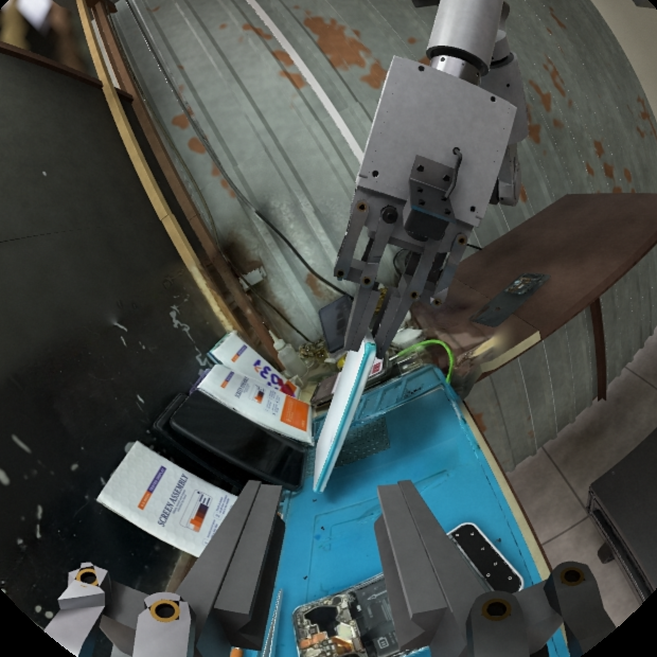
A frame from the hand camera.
**quick check: the spot at (290, 103) or the screen packet at pixel (258, 408) closer to cam?**
screen packet at pixel (258, 408)

**depth from camera for the silver tweezers at pixel (278, 606)
Give it in cm. Number only.**
17.3

**Estimate depth: the dark phone back cover at pixel (504, 302). Give it in cm. Number only.**
42.1

**Camera distance of the spot at (422, 156), in cm? Number only.**
16.0

**Range to the spot at (492, 6), in cm? Number only.**
9.4

